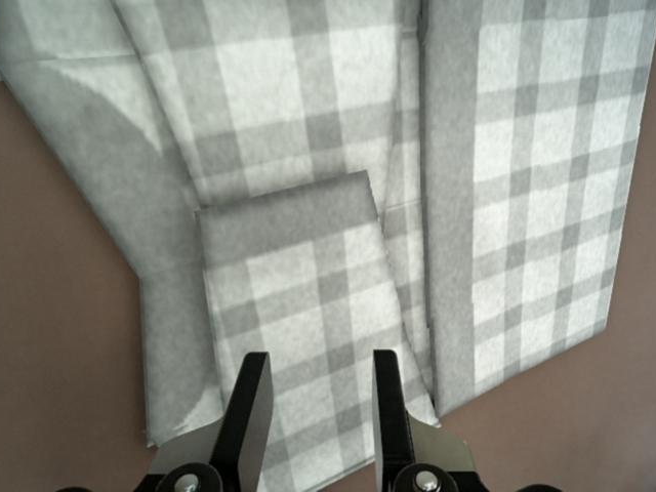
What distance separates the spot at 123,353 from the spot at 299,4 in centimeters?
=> 14.1 cm
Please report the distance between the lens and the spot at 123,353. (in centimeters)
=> 17.3 cm
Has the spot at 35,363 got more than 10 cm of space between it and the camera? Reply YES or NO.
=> YES
